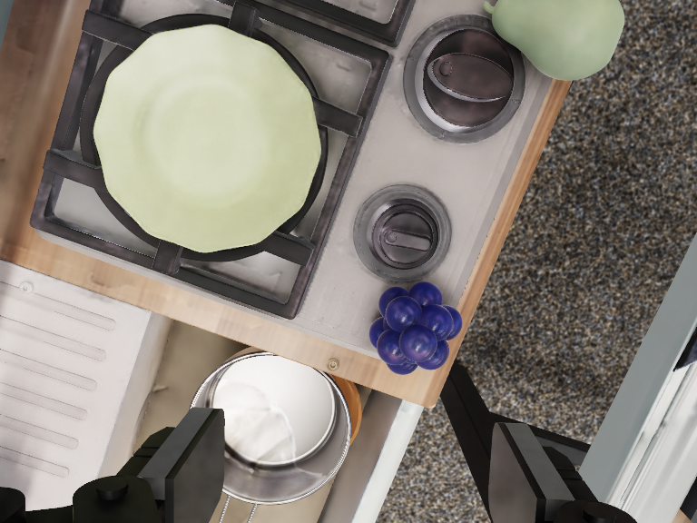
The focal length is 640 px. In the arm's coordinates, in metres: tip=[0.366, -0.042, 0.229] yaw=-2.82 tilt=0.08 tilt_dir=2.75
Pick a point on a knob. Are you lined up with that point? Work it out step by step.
Knob: at (460, 60)
Going straight down, the gripper lands at: (343, 280)
Offset right in the picture ≈ 0.047 m
Offset up in the picture ≈ 0.107 m
Picture right, in the arm's axes = (cos(yaw), sin(yaw)) = (cos(-2.82), sin(-2.82)) = (-0.949, -0.316)
Picture up, in the arm's axes = (-sin(yaw), cos(yaw)) = (0.316, -0.949)
Move = offset right × picture right + offset up × picture up = 0.047 × (-0.949, -0.316) + 0.107 × (0.316, -0.949) = (-0.011, -0.116) m
New position = tip + move = (0.366, -0.042) + (-0.011, -0.116) = (0.355, -0.158) m
Length of the move = √((-0.011)² + (-0.116)²) = 0.117 m
Lined up (within 0.02 m)? 0.117 ≥ 0.02, so no
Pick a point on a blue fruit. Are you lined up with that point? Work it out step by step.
Blue fruit: at (429, 326)
Going straight down, the gripper lands at: (343, 280)
Offset right in the picture ≈ 0.040 m
Offset up in the picture ≈ -0.014 m
Picture right, in the arm's axes = (cos(yaw), sin(yaw)) = (cos(-2.82), sin(-2.82)) = (-0.949, -0.316)
Picture up, in the arm's axes = (-sin(yaw), cos(yaw)) = (0.316, -0.949)
Move = offset right × picture right + offset up × picture up = 0.040 × (-0.949, -0.316) + (-0.014) × (0.316, -0.949) = (-0.042, 0.001) m
New position = tip + move = (0.366, -0.042) + (-0.042, 0.001) = (0.324, -0.041) m
Length of the move = √((-0.042)² + 0.001²) = 0.042 m
Lined up (within 0.02 m)? 0.042 ≥ 0.02, so no
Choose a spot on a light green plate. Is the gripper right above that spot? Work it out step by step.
Light green plate: at (182, 164)
Going straight down, the gripper lands at: (343, 280)
Offset right in the picture ≈ -0.076 m
Offset up in the picture ≈ 0.056 m
Picture right, in the arm's axes = (cos(yaw), sin(yaw)) = (cos(-2.82), sin(-2.82)) = (-0.949, -0.316)
Picture up, in the arm's axes = (-sin(yaw), cos(yaw)) = (0.316, -0.949)
Move = offset right × picture right + offset up × picture up = -0.076 × (-0.949, -0.316) + 0.056 × (0.316, -0.949) = (0.090, -0.029) m
New position = tip + move = (0.366, -0.042) + (0.090, -0.029) = (0.456, -0.071) m
Length of the move = √(0.090² + (-0.029)²) = 0.095 m
Lined up (within 0.02 m)? 0.095 ≥ 0.02, so no
